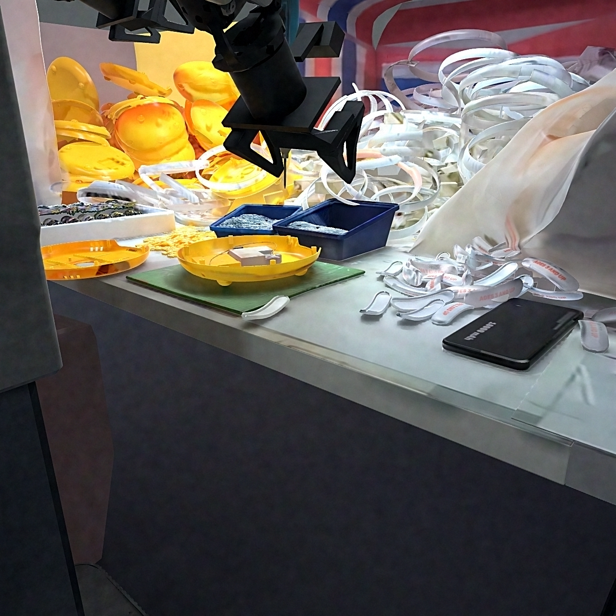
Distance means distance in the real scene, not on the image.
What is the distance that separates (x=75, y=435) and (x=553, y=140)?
3.168ft

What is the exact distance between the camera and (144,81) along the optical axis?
134.0 centimetres

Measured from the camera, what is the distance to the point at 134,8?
0.70 metres

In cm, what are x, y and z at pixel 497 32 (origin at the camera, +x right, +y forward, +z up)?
(49.9, 134.1, 72.8)

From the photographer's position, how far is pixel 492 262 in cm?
61.8

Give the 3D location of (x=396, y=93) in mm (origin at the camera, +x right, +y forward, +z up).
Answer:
(201, 1156, 488)

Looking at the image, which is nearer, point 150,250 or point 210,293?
point 210,293

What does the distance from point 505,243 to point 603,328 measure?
0.21 metres

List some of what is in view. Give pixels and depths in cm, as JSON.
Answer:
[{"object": "yellow round cover", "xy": [124, 258], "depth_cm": 78.9}, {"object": "white curved label strip", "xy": [275, 307], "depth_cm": 55.1}, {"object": "black power bank", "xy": [494, 332], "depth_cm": 46.1}]

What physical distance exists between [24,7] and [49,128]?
0.27 metres

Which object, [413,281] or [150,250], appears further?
[150,250]

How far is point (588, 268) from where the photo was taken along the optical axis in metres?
0.53

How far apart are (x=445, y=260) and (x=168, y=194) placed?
73.4cm

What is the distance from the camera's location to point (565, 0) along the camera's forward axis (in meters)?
1.23

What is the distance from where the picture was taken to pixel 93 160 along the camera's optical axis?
128.7cm

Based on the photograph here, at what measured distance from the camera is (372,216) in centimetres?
86.0

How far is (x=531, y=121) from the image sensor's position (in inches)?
26.73

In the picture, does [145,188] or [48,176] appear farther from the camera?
[48,176]
